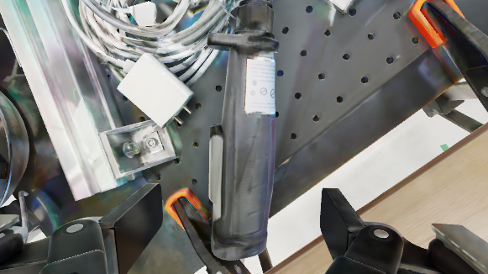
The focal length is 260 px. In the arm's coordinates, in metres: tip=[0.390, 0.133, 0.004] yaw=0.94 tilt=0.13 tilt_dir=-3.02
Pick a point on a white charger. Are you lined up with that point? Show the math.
White charger: pixel (162, 108)
Spot straight below the gripper: (256, 170)
Error right in the picture: about -0.077 m
Error up in the picture: about 0.045 m
Picture right, in the arm's axes = (cos(yaw), sin(yaw)) = (cos(0.94), sin(0.94)) = (0.590, 0.808)
Picture up, in the arm's axes = (-sin(yaw), cos(yaw)) = (-0.808, 0.590)
Move = error right * picture right + error up * picture up = -0.077 * (0.590, 0.808) + 0.045 * (-0.808, 0.590) = (-0.082, -0.036) m
Goal = tip + move = (0.390, 0.133) + (-0.082, -0.036) = (0.308, 0.097) m
Length of the move = sqrt((-0.082)^2 + (-0.036)^2) = 0.090 m
Lined up (within 0.02 m)? 0.090 >= 0.02, so no
